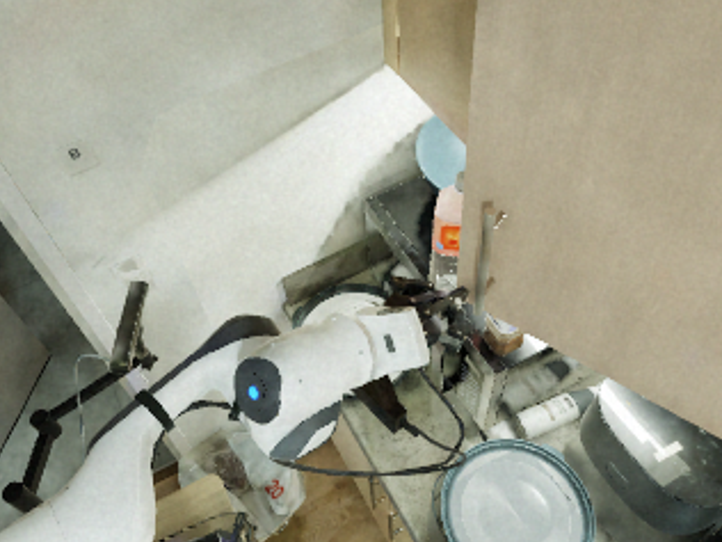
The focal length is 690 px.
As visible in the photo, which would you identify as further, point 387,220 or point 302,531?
point 302,531

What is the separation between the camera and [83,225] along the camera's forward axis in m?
1.18

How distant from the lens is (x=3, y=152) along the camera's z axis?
1004 mm

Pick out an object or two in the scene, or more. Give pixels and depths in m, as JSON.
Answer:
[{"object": "dark-rimmed disc", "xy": [531, 524], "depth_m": 1.216}]

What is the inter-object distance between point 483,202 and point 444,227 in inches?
14.24

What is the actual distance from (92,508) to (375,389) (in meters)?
0.33

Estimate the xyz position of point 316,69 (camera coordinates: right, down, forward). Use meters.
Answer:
(-0.081, -0.355, 1.194)

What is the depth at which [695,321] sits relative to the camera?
70.7 cm

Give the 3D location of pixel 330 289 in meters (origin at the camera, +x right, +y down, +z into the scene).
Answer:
(-0.078, 0.043, 1.665)

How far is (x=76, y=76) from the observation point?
38.43 inches

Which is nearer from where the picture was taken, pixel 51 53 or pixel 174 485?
pixel 51 53

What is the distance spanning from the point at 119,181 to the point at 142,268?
0.23 m

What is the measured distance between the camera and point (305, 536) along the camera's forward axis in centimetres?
218.5

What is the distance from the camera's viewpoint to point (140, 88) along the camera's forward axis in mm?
1044

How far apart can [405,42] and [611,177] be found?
2.023ft

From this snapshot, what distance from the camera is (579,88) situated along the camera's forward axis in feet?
1.92

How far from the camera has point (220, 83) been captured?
111.3 centimetres

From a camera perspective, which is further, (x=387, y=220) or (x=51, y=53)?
(x=387, y=220)
